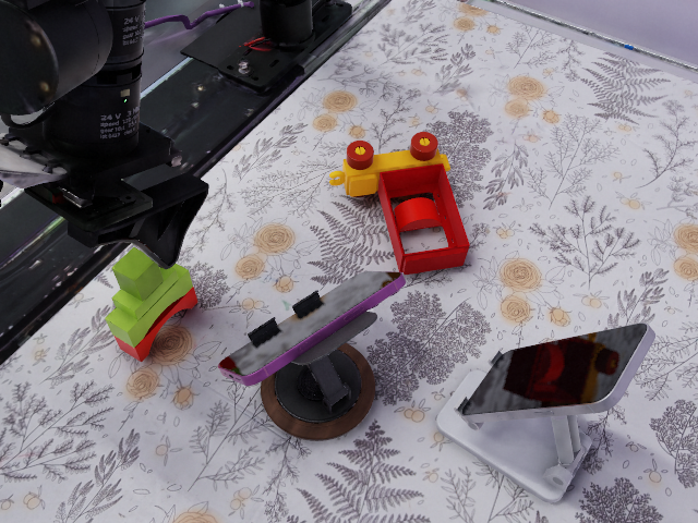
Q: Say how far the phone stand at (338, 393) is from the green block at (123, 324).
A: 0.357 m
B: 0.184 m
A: B: 0.184 m
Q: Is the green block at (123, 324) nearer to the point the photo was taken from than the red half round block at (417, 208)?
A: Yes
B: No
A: A: Yes
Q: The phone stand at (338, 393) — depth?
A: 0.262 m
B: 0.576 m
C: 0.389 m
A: B: 0.576 m
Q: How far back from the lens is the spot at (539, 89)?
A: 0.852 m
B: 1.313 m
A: A: 0.852 m
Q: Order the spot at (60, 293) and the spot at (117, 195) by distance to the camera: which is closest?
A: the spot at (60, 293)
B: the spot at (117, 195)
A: B: the spot at (117, 195)
